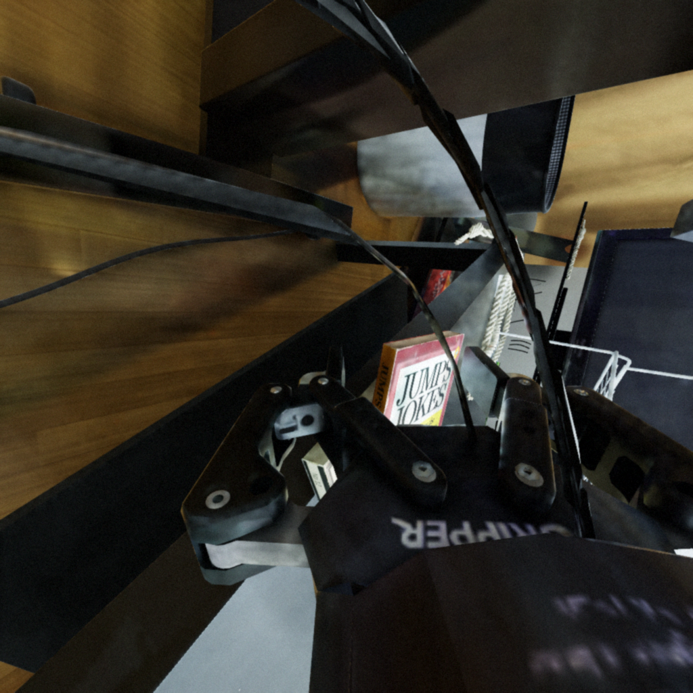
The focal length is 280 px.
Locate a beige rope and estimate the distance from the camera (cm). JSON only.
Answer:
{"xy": [492, 344], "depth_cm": 49.0}

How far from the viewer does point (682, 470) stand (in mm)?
76

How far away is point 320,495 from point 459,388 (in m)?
0.126

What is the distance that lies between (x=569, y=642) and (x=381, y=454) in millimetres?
49

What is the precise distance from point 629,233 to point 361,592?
1.546m

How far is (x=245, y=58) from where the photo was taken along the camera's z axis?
33.2cm

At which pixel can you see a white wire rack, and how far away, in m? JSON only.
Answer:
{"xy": [610, 394], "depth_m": 0.431}

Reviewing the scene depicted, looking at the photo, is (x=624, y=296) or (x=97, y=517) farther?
(x=624, y=296)

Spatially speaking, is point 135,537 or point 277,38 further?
point 135,537

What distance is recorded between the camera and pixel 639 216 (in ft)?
4.042

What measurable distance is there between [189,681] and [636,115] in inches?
79.57

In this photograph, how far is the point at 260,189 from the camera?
1.648 ft

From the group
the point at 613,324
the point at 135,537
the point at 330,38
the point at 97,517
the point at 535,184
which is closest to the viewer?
the point at 330,38

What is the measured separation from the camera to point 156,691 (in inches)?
4.51

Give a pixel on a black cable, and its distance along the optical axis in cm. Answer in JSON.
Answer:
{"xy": [158, 248], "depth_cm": 46.1}

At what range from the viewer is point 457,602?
0.034 metres

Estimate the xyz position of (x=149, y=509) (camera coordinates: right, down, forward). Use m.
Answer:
(-0.229, 0.191, 0.330)

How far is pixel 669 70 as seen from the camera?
236 millimetres

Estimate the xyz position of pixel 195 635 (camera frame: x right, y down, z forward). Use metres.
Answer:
(-0.067, 0.129, 0.126)

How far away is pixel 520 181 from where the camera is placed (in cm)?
62.0
